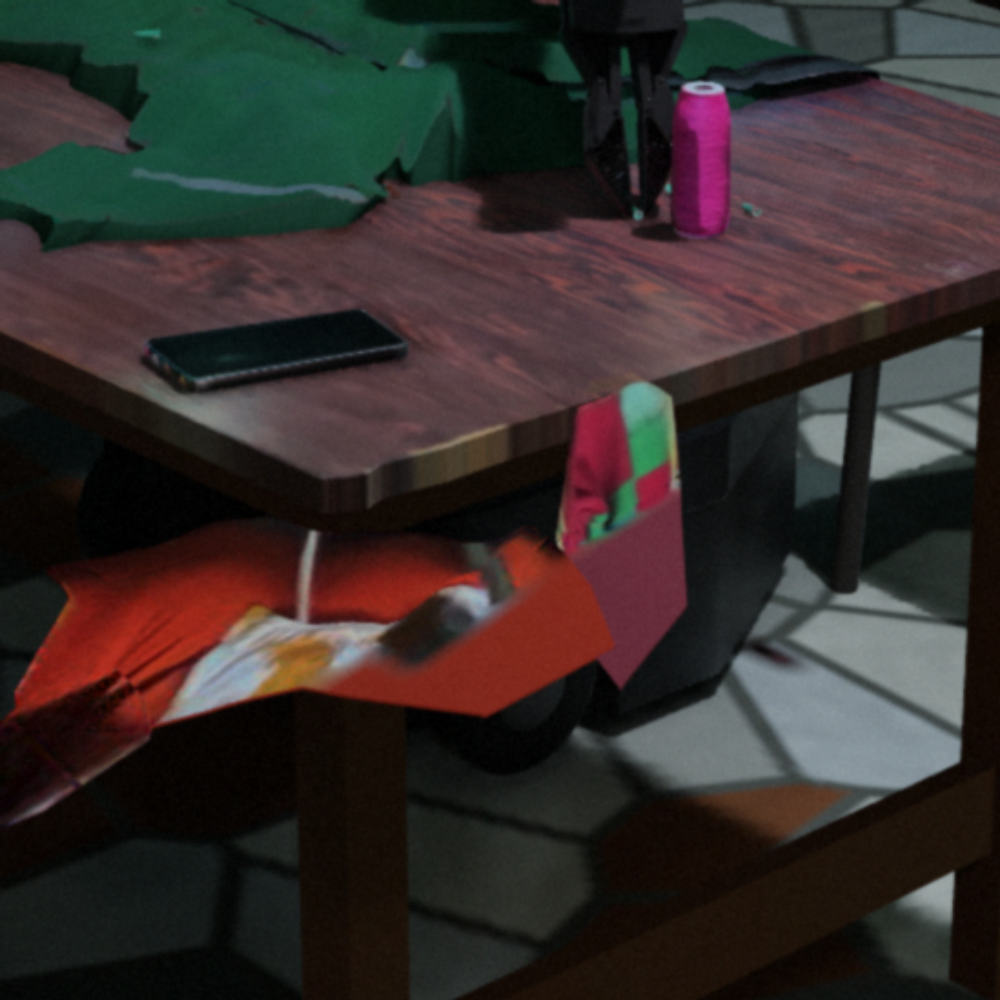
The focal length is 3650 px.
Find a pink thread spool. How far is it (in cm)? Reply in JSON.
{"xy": [691, 210], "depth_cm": 253.7}
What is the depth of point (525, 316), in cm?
239.3
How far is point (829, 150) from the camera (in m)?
2.749
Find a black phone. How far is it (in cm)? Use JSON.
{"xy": [321, 346], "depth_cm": 229.6}
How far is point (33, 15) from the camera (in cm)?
290.1
